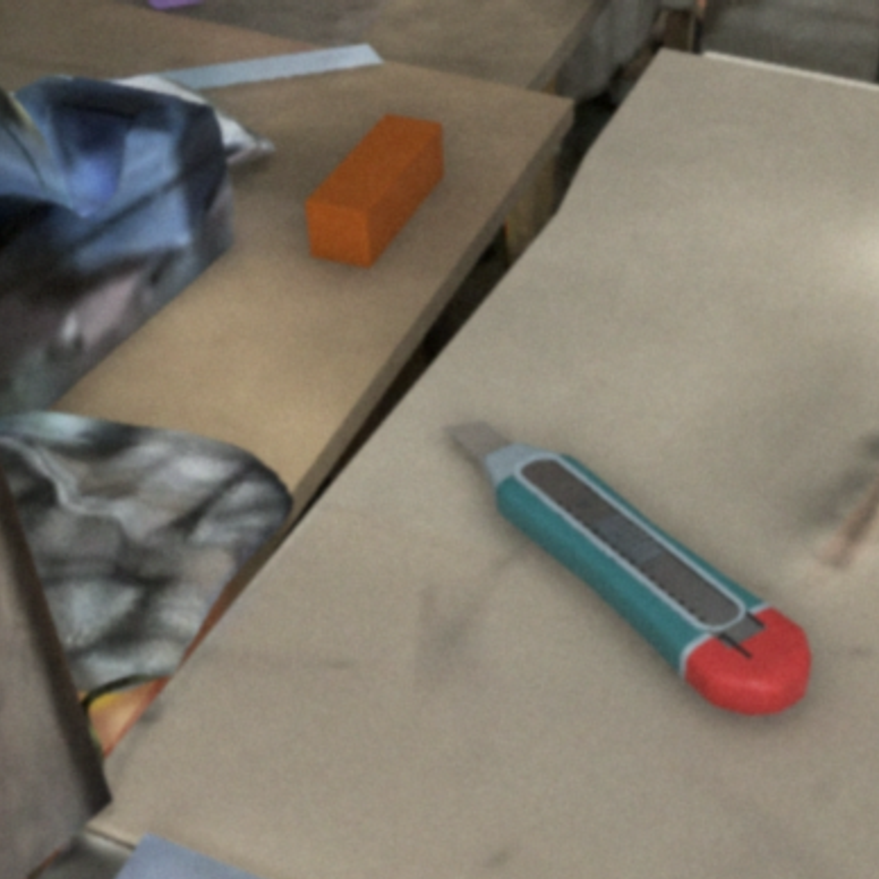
Q: How wide is the small orange box located at 359,191 where the fingers would close on it? Use a full sentence.
A: From the image, the width of the small orange box located at 359,191 is estimated at 4.1 centimetres.
Q: Which is the more faraway one, the long strip located at 291,66 or the small orange box located at 359,191? Use a full sentence.
A: Ranking the long strip located at 291,66 and the small orange box located at 359,191 by depth, the farther comes out as the long strip.
